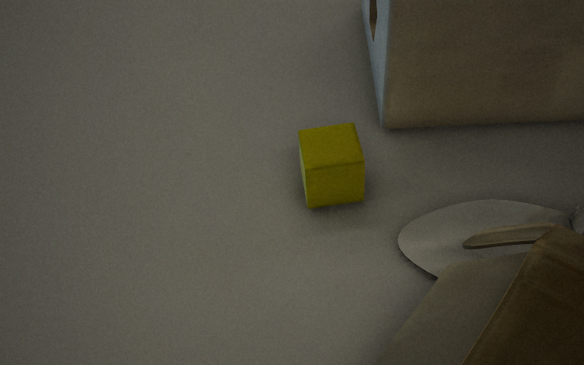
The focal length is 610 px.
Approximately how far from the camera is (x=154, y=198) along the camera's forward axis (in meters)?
0.327

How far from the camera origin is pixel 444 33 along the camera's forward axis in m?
0.309

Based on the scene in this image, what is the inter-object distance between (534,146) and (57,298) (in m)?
0.263

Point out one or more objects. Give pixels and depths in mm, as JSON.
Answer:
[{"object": "yellow toy cube", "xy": [328, 186], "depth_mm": 305}]

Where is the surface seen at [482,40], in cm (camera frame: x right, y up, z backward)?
(9.8, 7.3, -31.2)

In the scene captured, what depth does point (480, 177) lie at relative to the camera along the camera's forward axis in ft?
1.069

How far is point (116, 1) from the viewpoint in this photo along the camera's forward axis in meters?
0.475

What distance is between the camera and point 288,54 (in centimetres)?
41.4

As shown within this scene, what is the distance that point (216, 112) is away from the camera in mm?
375

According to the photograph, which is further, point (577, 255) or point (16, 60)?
point (16, 60)

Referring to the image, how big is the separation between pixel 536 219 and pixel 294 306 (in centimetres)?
12.7

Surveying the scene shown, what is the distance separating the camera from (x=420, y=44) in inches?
12.32

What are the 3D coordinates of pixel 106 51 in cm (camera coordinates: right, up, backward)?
(-13.1, 9.3, -42.8)

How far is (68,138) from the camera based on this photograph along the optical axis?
365 mm

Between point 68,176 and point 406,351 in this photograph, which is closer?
point 406,351

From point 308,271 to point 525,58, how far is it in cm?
16.1

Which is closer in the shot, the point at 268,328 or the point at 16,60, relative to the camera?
the point at 268,328

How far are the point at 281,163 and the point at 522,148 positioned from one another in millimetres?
135
